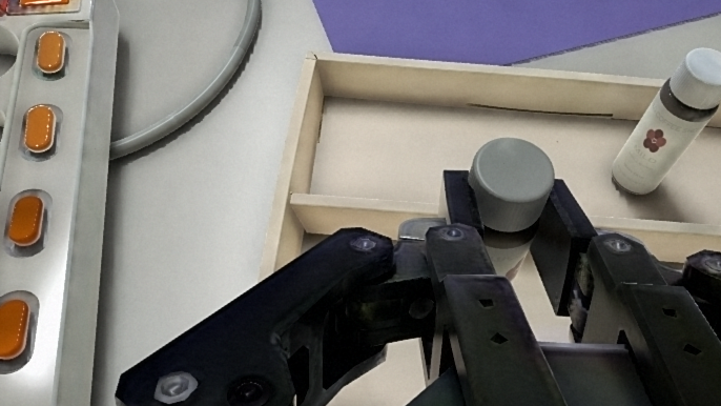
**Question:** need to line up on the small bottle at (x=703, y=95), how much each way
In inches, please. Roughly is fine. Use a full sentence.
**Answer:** Aiming the tool tip at the small bottle at (x=703, y=95) without moving forward requires 4 inches right and 0 inches up.

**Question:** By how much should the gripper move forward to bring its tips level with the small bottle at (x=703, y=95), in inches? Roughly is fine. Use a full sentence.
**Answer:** To be level with the small bottle at (x=703, y=95), the gripper must still advance 3 inches.

